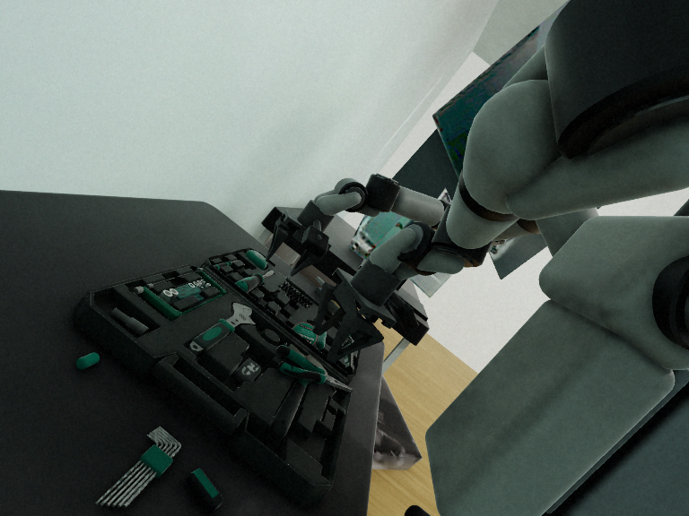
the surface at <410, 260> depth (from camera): 18.4 inches
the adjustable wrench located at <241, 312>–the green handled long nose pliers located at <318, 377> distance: 6.6 inches
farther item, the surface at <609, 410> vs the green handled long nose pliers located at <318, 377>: the green handled long nose pliers located at <318, 377>
